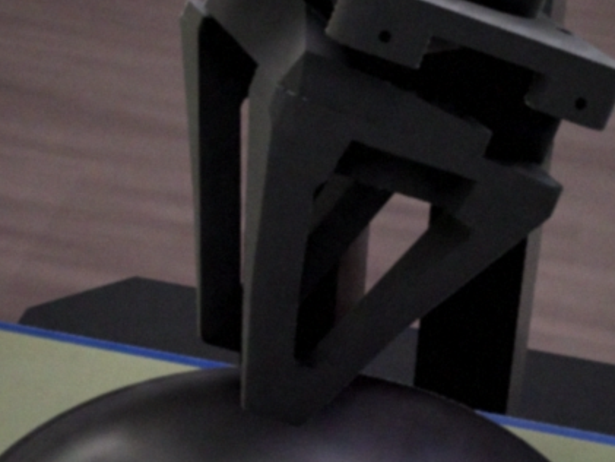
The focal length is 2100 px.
[INFO] the surface at (592, 114) observed depth: 0.42 metres.
[INFO] the surface at (533, 100) to the surface at (536, 287) straight line: 1.59 metres.
[INFO] the surface at (316, 376) depth (from camera): 0.45 metres.
[INFO] range to the surface at (503, 341): 1.07 metres.
[INFO] far object the surface at (533, 100) vs the surface at (494, 268): The surface at (494, 268).
[INFO] depth of the surface at (479, 366): 1.08 metres.
